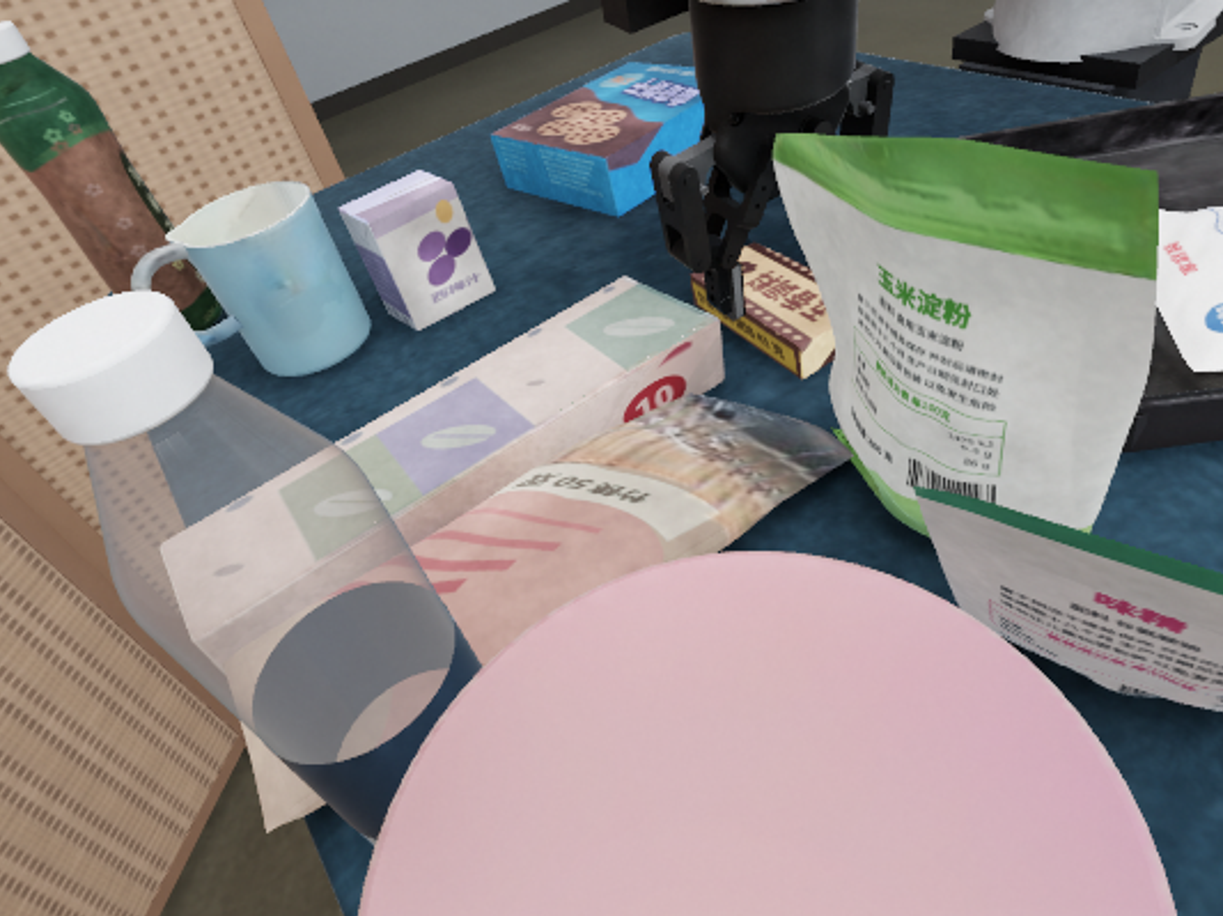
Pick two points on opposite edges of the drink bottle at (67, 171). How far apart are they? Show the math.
Physical size ~ 5.9 cm
Edges: (40, 192), (115, 135)
Apparent size = sqrt((115 - 40)**2 + (192 - 135)**2) = 94 px
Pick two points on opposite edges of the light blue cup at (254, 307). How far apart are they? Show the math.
Physical size ~ 11.9 cm
Edges: (204, 207), (289, 376)
Apparent size = sqrt((289 - 204)**2 + (376 - 207)**2) = 189 px
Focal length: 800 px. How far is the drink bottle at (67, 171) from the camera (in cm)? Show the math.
Distance from the camera = focal length * physical size / apparent size = 800 * 5.9 / 94 = 50.2 cm
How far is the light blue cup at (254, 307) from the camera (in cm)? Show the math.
Distance from the camera = focal length * physical size / apparent size = 800 * 11.9 / 189 = 50.4 cm
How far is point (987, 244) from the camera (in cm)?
22.5
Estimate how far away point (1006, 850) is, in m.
0.068
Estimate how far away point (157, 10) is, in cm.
80.7
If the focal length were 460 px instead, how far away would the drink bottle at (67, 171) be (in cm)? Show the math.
Distance from the camera = focal length * physical size / apparent size = 460 * 5.9 / 94 = 28.9 cm
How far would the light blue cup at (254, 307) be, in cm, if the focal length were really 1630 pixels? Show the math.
Distance from the camera = focal length * physical size / apparent size = 1630 * 11.9 / 189 = 102.6 cm
